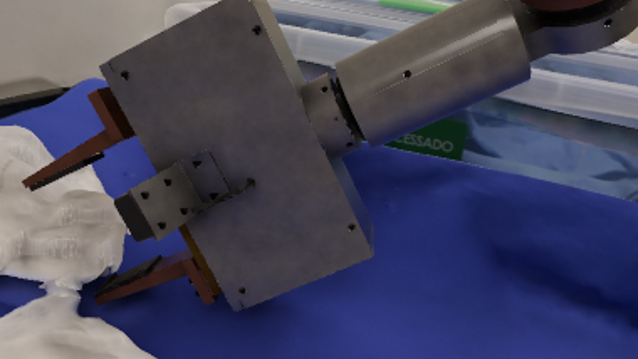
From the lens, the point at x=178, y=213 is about 0.29 m away.
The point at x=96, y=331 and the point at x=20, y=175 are 0.11 m apart.
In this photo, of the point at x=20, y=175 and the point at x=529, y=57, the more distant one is the point at x=20, y=175.
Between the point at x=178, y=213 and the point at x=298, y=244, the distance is 0.06 m.
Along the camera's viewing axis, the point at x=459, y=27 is 0.27 m out.
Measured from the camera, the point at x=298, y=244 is 0.30 m away.
